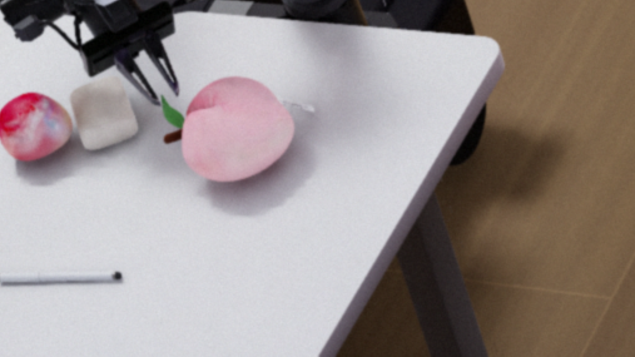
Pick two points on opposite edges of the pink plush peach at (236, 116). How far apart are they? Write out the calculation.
Actual size ≈ 11.1 cm
Endpoints: (225, 77), (253, 175)
Size in the image = √((253 - 225)² + (175 - 77)²) = 102 px
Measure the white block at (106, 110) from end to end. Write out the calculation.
Actual size ≈ 6.0 cm
Endpoints: (76, 121), (130, 103)
Size in the image = √((130 - 76)² + (121 - 103)²) = 57 px
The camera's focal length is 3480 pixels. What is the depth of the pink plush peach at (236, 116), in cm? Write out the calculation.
Distance from the camera = focal length × actual size / size in the image = 3480 × 11.1 / 102 = 378.7 cm
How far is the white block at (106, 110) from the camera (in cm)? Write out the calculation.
Distance from the camera = focal length × actual size / size in the image = 3480 × 6.0 / 57 = 366.3 cm
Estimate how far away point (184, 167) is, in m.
3.662
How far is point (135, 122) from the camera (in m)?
3.719
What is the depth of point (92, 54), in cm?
364.6
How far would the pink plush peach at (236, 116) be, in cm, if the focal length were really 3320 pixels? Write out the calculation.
Distance from the camera = focal length × actual size / size in the image = 3320 × 11.1 / 102 = 361.3 cm
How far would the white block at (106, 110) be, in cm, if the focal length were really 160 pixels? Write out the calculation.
Distance from the camera = focal length × actual size / size in the image = 160 × 6.0 / 57 = 16.8 cm
